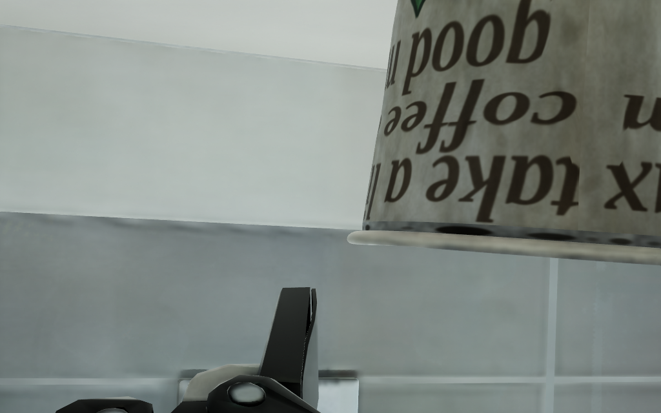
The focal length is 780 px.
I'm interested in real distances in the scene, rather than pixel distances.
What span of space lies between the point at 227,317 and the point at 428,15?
0.365 meters

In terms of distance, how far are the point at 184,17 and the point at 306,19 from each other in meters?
0.065

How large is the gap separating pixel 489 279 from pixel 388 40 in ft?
0.650

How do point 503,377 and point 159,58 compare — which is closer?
point 159,58

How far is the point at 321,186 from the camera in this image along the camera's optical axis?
0.508 m

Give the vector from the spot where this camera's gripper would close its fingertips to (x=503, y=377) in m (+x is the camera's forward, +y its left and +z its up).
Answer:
(0.383, -0.080, -0.098)

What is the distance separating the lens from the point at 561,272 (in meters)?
0.568

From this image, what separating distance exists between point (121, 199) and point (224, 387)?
37.6 cm

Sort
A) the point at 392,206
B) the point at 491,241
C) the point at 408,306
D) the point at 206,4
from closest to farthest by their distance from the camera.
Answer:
1. the point at 491,241
2. the point at 392,206
3. the point at 206,4
4. the point at 408,306

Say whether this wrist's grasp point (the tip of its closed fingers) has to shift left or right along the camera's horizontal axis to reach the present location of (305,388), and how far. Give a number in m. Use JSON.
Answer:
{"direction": "left", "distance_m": 0.045}

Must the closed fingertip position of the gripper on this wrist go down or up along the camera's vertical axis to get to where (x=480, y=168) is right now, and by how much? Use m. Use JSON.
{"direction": "up", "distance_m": 0.029}

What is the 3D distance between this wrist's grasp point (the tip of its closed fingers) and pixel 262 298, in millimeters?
348

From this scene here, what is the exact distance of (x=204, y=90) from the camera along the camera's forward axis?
48.8 cm

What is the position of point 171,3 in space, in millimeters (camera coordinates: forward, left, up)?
(391, 79, 101)

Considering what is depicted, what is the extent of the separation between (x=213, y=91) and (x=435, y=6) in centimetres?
34.6

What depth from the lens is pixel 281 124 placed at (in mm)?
502

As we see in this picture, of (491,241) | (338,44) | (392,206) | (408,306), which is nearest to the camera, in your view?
(491,241)

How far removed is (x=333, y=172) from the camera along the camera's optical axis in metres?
0.511

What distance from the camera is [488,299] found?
0.551 m

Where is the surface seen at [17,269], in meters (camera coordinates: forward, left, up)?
(0.462, 0.185, -0.037)

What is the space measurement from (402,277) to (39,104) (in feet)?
0.838

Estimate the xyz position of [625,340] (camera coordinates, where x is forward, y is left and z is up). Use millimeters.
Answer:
(582, -219, -99)

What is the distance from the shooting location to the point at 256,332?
502 mm

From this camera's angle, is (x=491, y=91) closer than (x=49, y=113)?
Yes

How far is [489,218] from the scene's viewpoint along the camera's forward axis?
14.2cm

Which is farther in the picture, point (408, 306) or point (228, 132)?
point (408, 306)

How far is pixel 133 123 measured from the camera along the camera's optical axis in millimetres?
475
